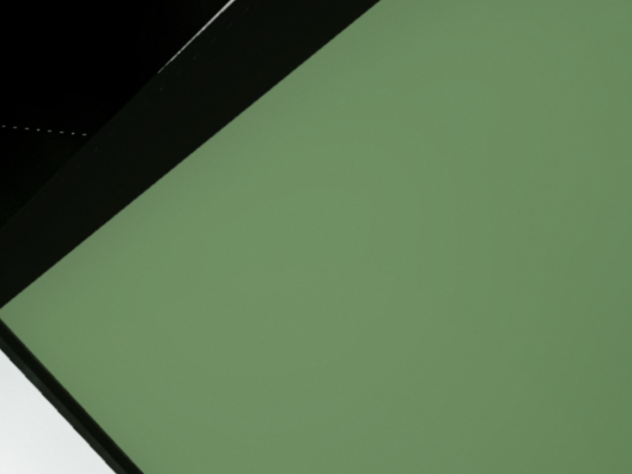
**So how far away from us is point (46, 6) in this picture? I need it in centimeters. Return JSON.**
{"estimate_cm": 231}

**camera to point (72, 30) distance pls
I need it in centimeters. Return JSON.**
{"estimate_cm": 231}

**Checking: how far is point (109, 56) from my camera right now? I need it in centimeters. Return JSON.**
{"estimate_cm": 231}

